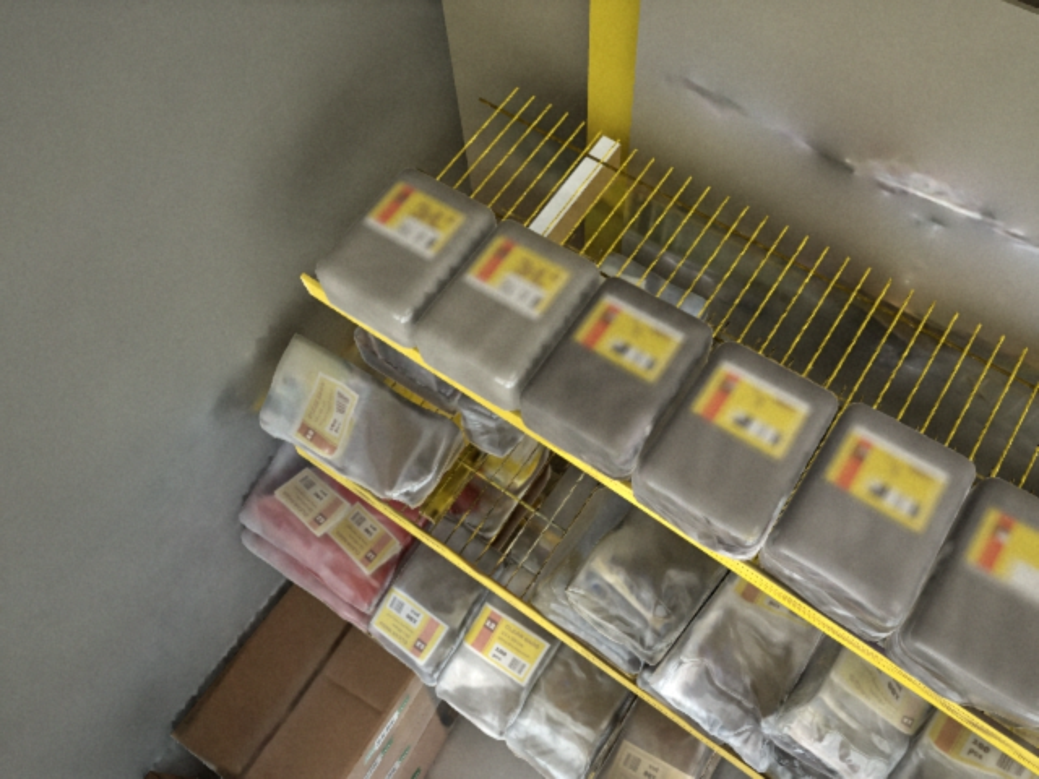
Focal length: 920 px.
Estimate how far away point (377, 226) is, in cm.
97.2
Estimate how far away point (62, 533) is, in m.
1.06
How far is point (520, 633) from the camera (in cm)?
121.9
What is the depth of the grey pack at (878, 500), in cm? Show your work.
Real size ~ 18.5 cm
Endpoints: (818, 609), (917, 431)
Size in the image = sqrt((917 - 818)**2 + (609 - 431)**2) = 204 px
Distance = focal length * real size / size in the image = 920 * 18.5 / 204 = 83.4 cm
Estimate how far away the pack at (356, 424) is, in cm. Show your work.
Real size ~ 25.4 cm
Endpoints: (273, 377), (443, 473)
Size in the image = sqrt((443 - 273)**2 + (473 - 377)**2) = 195 px
Distance = focal length * real size / size in the image = 920 * 25.4 / 195 = 119.8 cm
